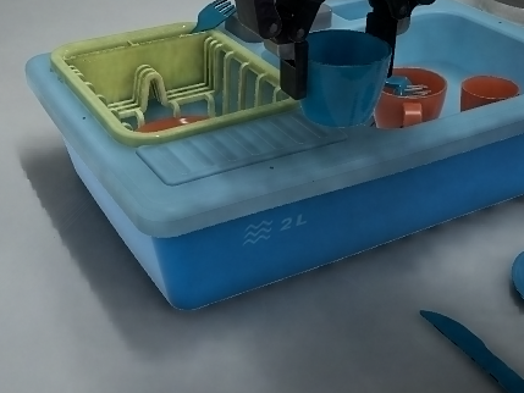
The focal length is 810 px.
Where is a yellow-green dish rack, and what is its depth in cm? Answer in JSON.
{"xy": [108, 82], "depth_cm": 64.2}
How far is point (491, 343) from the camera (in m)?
0.492
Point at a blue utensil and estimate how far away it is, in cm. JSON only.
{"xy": [505, 375], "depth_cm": 46.3}
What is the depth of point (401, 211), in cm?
56.2
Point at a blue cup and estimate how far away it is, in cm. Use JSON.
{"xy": [360, 56], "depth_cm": 50.6}
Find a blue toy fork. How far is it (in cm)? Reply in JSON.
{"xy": [215, 18], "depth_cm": 66.5}
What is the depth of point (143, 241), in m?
0.514
